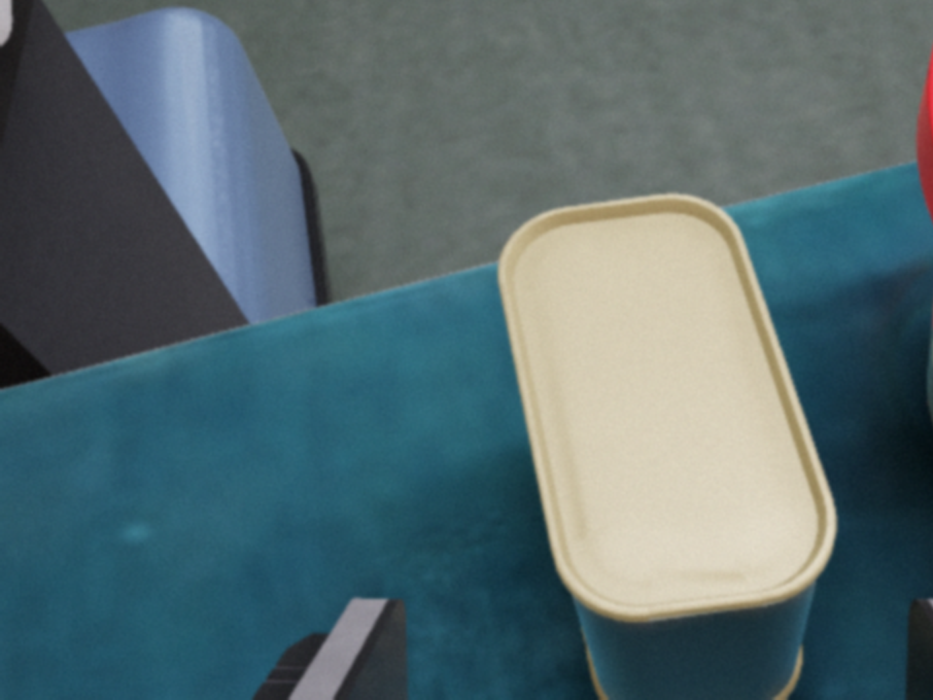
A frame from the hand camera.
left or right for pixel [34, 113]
left
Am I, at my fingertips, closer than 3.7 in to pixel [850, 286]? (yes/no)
no
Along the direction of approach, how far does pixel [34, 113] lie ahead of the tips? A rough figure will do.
28 cm
